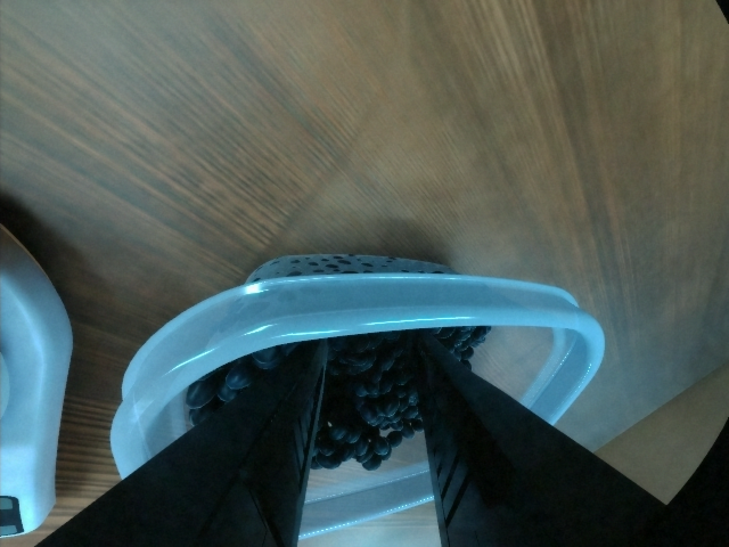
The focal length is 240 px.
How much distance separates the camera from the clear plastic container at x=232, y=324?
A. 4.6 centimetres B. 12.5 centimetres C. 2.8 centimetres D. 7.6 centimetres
A
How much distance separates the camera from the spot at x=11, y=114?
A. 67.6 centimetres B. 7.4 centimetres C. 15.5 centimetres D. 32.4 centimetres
B
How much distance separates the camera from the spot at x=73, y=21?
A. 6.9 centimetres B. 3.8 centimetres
A
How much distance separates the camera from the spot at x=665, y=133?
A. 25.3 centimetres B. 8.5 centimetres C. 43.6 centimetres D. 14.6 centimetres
D
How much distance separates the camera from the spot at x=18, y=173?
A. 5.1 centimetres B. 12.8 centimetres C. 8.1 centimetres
C
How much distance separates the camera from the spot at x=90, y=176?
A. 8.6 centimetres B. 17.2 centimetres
A
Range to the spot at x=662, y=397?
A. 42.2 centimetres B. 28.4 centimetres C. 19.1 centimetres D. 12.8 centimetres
A
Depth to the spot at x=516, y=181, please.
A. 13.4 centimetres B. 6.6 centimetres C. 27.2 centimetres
A
